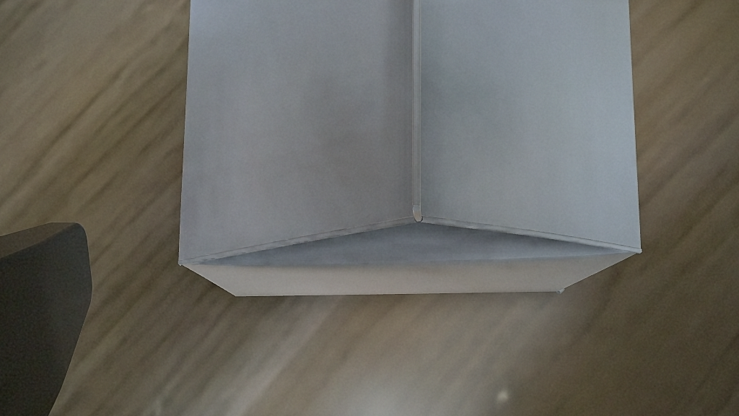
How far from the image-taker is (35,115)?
22.1 cm

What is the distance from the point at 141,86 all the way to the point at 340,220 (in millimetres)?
120

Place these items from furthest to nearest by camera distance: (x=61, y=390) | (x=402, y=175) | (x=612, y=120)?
(x=61, y=390) → (x=612, y=120) → (x=402, y=175)

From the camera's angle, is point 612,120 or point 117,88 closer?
point 612,120

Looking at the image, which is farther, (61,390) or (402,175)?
(61,390)

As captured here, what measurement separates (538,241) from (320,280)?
44 millimetres

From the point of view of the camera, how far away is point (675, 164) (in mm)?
222

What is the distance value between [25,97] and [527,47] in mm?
143

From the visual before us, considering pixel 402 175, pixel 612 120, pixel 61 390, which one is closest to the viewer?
pixel 402 175

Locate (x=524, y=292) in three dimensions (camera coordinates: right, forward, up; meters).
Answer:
(0.038, 0.215, -0.021)

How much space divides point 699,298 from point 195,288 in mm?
123

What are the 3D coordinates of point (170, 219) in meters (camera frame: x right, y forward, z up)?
(-0.049, 0.217, -0.003)

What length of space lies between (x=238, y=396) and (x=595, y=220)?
10.8 centimetres

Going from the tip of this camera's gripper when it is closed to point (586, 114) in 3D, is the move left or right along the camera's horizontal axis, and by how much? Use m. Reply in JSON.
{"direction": "right", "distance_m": 0.026}

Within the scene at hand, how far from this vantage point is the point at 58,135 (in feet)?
0.721

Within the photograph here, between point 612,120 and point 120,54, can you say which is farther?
point 120,54

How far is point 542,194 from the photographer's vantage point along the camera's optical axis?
12.7 centimetres

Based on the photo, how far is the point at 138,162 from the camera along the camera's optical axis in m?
0.219

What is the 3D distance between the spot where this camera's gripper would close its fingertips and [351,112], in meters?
0.024

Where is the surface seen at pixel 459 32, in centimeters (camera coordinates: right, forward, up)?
(1.2, 12.0, 2.4)

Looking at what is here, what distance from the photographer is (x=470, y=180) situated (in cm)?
11.8

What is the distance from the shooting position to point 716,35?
228mm

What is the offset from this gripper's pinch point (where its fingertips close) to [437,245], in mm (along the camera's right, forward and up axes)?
(3, 27, 2)

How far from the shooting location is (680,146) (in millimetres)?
223

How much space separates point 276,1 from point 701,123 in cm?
13.5

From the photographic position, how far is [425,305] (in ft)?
0.702

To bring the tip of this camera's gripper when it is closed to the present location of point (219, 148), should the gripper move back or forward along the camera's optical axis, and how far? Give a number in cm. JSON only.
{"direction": "forward", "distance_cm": 2.4}
